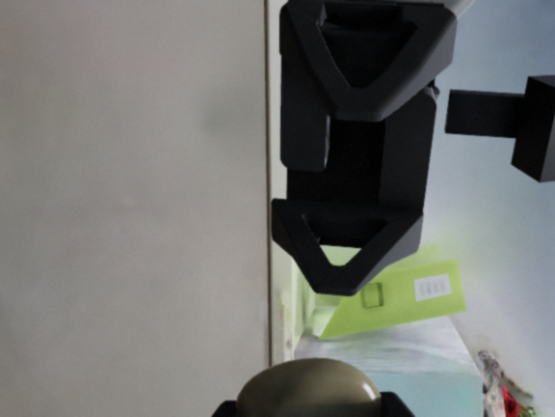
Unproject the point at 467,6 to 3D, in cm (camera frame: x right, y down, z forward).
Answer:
(10.7, -11.3, 32.9)

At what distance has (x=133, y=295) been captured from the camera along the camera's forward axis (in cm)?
91.7

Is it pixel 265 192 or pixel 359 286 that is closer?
pixel 359 286

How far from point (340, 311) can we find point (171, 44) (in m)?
0.540

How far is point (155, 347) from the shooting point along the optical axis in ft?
3.006

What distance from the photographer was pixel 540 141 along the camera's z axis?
25.5cm

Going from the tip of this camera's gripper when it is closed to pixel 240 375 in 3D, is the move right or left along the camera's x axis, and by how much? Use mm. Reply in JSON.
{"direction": "left", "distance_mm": 61}

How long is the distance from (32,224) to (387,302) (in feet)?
1.985

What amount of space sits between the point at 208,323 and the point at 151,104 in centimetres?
33.8

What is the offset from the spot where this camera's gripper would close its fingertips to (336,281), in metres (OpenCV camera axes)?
(0.015, -0.015, 0.093)

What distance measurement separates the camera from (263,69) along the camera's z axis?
876 mm

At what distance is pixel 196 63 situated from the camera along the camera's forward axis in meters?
0.888

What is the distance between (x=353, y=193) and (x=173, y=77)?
0.660m

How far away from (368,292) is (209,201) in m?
0.358

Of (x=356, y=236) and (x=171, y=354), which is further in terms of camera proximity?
(x=171, y=354)

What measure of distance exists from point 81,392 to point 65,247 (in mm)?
224

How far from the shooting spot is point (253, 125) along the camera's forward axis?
0.881m

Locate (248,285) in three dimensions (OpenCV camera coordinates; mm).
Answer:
(-43, 114, 893)

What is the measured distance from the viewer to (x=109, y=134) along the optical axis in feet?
2.987

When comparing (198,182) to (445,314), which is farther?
(445,314)

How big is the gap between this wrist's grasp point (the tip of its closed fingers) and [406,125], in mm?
163

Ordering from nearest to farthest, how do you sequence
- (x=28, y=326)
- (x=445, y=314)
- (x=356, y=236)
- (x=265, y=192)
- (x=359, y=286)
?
(x=359, y=286) < (x=356, y=236) < (x=265, y=192) < (x=28, y=326) < (x=445, y=314)

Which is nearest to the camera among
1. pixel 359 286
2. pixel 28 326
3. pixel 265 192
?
pixel 359 286

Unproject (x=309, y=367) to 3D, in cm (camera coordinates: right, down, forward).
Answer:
(0.5, 2.7, 10.0)

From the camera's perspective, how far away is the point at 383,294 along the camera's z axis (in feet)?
3.500

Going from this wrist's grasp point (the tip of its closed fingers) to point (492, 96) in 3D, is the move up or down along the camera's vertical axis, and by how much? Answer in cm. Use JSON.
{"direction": "up", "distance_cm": 9.2}

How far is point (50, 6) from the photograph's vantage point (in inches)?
35.94
